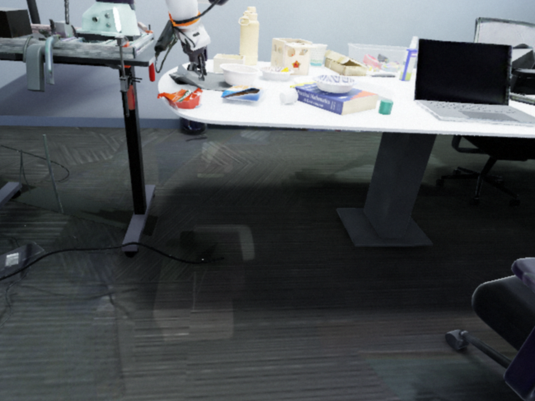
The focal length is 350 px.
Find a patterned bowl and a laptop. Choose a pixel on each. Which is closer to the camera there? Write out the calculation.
Patterned bowl: pixel (283, 75), depth ≈ 147.7 cm
Laptop: pixel (443, 87), depth ≈ 129.8 cm
Compare the depths: 129.8 < 147.7
Closer: laptop
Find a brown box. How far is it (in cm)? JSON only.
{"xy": [347, 64], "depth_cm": 190.1}
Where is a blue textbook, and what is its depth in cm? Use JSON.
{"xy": [355, 101], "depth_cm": 110.0}
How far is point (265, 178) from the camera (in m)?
2.347
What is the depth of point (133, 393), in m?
1.044
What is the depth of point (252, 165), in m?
2.520
